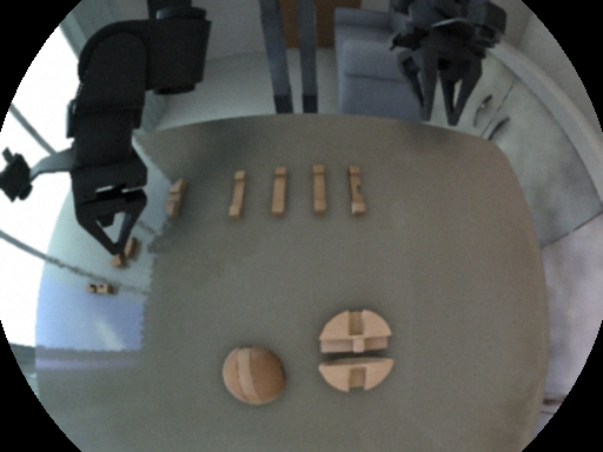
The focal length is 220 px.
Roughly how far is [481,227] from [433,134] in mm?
154

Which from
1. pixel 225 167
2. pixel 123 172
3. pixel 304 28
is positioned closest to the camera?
pixel 123 172

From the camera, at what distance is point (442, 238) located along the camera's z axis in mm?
200

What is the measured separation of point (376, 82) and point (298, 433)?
138.3 cm

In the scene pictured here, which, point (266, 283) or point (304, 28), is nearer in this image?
point (266, 283)

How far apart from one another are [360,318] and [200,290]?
0.15m

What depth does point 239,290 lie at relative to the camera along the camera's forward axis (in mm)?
193

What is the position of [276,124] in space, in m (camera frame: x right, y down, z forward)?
(-0.036, -0.144, 0.282)

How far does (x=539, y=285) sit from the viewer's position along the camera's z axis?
0.519 ft

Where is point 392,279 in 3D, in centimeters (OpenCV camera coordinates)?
(8.6, 5.0, 18.8)

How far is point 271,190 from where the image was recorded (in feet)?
0.77

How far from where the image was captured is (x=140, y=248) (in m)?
0.22

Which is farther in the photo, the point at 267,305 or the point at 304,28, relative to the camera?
the point at 304,28

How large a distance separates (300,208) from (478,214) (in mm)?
222

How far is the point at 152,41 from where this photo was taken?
8.5 cm

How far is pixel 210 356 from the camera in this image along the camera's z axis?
0.548 feet

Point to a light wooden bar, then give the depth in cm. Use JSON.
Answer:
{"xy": [279, 206], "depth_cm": 21.4}

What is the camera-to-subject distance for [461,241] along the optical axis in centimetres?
19.6
